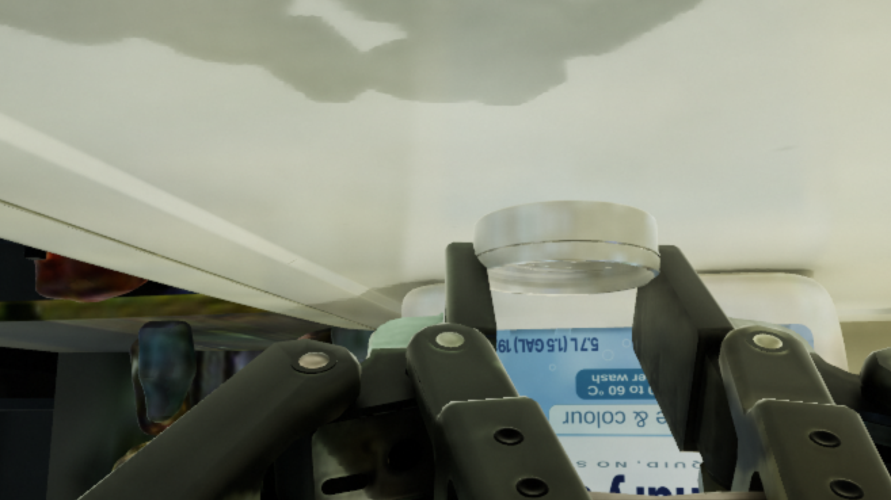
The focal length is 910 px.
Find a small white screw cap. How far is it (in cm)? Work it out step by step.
Location: (521, 239)
Opposite edges: (473, 247), (657, 247)
Size in the image = 657 - 473 = 184 px
Actual size ≈ 3.1 cm
Distance from the camera = focal length · actual size / size in the image = 910 · 3.1 / 184 = 15.3 cm
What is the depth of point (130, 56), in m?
0.175
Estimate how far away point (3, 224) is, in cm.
30.9
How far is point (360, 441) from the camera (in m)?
0.119
